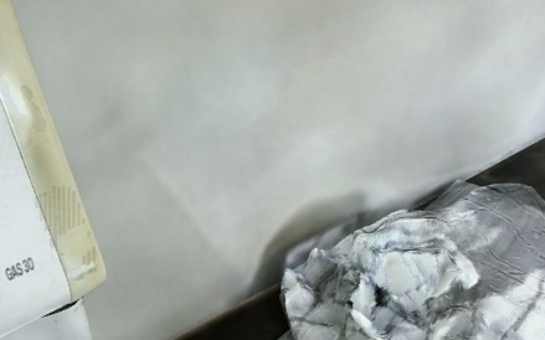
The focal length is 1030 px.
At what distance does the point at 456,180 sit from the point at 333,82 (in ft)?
0.751

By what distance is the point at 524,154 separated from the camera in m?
1.106

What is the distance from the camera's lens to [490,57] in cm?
103.9

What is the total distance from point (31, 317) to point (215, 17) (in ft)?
1.267

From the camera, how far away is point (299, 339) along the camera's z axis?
86.6 cm

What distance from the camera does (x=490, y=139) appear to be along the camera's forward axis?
1.090m

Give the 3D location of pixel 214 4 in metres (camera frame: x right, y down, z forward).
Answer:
(-0.045, -0.127, 0.802)

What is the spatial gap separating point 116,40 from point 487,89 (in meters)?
0.441

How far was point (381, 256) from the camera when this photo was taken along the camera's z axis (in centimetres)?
88.3

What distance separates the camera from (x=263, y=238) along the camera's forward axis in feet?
3.066

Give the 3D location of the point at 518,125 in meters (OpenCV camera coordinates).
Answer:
(0.253, -0.045, 1.110)

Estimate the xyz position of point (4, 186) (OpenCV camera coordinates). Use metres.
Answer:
(-0.121, 0.007, 0.459)

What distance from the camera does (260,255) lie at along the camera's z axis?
0.939m

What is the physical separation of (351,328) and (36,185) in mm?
410

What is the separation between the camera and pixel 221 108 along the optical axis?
0.846m

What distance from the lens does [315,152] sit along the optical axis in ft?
3.067
